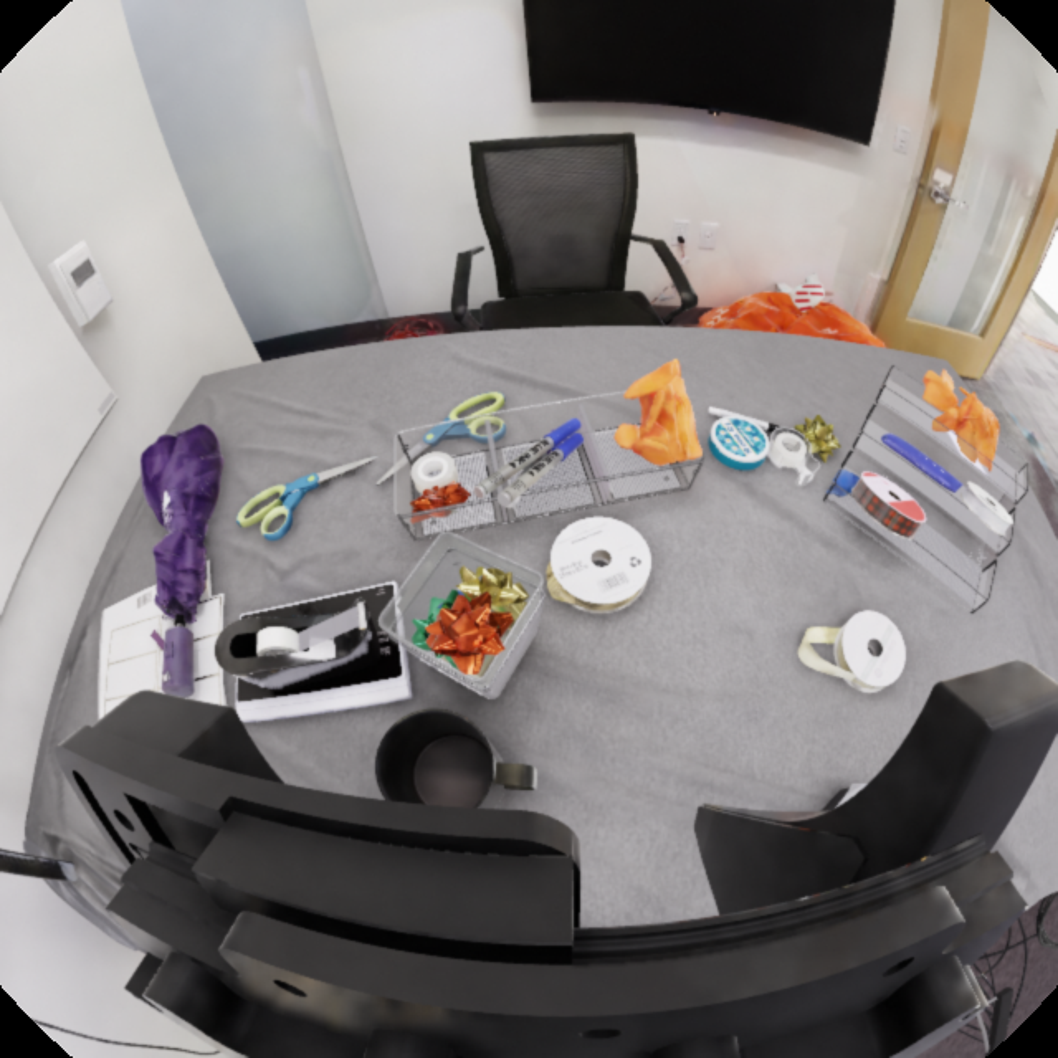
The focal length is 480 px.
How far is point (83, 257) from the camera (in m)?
0.416
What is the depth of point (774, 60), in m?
0.866
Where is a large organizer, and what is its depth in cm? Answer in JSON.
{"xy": [941, 549], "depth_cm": 45.0}
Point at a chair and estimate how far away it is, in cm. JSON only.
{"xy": [569, 268], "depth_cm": 128.4}
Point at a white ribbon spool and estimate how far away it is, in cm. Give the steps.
Position in the image: (567, 579)
Edges: (552, 549), (646, 580)
Span in the image = √((646 - 552)² + (580 - 549)²) = 99 px
Physical span ≈ 9.7 cm
Distance = focal length × physical span / span in the image = 480 × 9.7 / 99 = 47.0 cm
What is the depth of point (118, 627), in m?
0.473
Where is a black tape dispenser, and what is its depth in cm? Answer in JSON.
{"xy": [346, 632], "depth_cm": 39.9}
